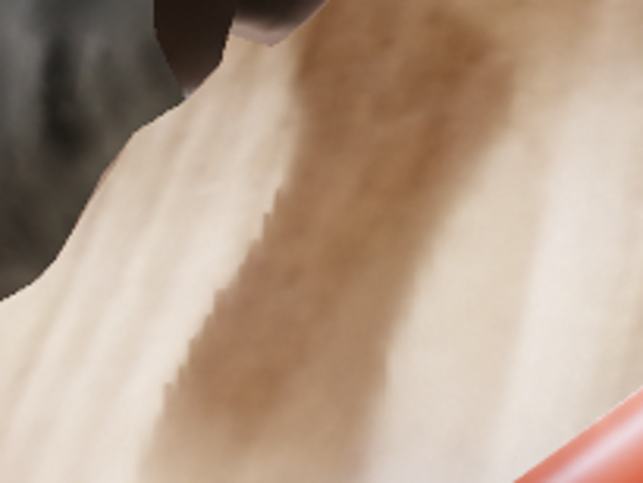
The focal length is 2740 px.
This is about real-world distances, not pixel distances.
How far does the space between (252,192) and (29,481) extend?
47mm

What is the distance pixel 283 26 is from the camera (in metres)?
0.309

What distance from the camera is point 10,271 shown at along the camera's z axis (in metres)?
0.227

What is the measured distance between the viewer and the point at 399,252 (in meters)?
0.292

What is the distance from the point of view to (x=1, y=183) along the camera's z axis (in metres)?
0.221

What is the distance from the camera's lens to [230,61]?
325mm

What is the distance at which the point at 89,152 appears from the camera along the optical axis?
0.703 feet

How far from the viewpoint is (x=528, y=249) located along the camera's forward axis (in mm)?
289

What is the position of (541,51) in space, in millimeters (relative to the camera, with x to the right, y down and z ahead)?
(25, -22, 317)

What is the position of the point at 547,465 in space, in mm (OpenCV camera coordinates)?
(20, 20, 244)

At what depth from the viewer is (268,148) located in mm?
310

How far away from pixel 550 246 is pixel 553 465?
49 millimetres

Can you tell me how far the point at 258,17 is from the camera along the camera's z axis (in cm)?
30.2

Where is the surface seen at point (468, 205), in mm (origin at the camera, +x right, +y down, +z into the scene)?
(16, -4, 296)
